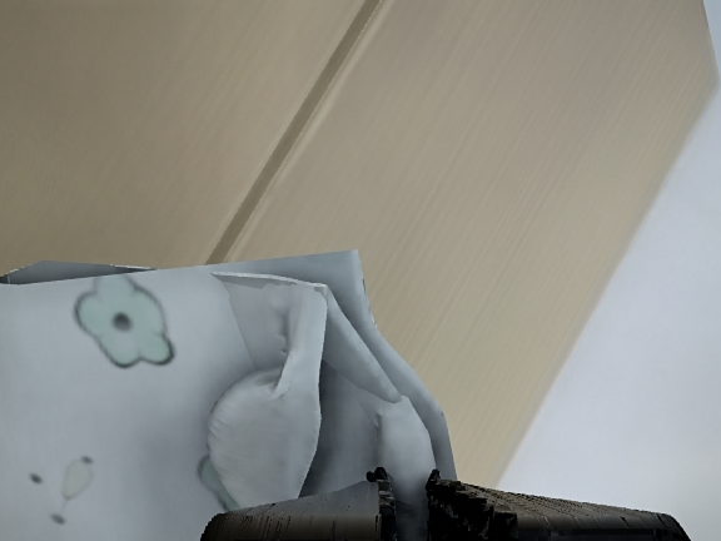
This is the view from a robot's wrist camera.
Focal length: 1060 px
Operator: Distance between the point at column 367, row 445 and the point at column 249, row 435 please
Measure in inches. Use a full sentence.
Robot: The distance from the point at column 367, row 445 to the point at column 249, row 435 is 0.9 inches.
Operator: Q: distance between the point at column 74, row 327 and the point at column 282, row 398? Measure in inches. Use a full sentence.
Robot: The real-world distance between the point at column 74, row 327 and the point at column 282, row 398 is approximately 1.5 inches.
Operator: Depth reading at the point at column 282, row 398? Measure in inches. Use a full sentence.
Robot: Along the camera's viewing axis, the point at column 282, row 398 is 6.8 inches out.
